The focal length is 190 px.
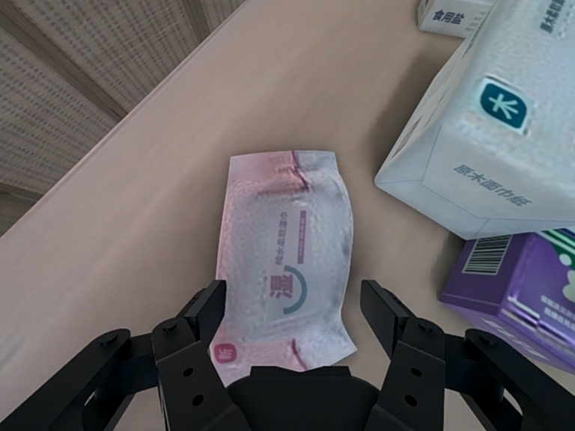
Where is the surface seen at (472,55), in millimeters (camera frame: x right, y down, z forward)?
(108, -94, 111)

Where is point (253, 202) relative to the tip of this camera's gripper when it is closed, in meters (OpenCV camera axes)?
(-0.027, -0.058, 0.004)

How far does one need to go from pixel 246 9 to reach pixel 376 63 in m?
0.160

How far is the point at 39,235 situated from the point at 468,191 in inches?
12.44

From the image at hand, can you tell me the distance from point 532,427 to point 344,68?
0.256m

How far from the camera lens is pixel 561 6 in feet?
0.355

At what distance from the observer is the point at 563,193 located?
0.088m

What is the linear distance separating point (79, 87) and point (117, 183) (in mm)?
903

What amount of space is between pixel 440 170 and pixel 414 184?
0.022 metres

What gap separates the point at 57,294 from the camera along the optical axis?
142mm

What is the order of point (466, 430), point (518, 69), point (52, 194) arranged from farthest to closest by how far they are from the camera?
point (52, 194) > point (466, 430) > point (518, 69)

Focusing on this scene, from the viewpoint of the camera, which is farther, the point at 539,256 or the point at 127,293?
the point at 127,293

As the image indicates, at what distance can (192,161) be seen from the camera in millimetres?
170

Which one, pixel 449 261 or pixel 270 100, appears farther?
pixel 270 100

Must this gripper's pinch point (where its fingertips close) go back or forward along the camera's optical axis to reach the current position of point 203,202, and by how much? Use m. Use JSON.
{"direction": "forward", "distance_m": 0.035}

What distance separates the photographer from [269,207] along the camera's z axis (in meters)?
0.129

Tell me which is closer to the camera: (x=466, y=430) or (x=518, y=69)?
(x=518, y=69)

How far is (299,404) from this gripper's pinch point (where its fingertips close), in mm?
77

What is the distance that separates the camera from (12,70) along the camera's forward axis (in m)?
0.552

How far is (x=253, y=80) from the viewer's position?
192mm

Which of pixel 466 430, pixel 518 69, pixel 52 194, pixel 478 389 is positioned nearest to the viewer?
pixel 478 389

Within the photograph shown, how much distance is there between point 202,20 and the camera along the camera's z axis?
76.5 centimetres

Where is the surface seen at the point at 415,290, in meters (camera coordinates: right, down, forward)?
(0.100, 0.058, 0.146)

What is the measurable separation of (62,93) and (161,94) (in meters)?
0.867

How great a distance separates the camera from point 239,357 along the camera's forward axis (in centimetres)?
11.6

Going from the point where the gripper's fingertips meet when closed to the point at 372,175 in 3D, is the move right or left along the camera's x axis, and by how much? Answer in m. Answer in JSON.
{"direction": "right", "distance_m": 0.072}

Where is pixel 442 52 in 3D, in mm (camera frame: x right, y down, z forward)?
(168, -177, 205)
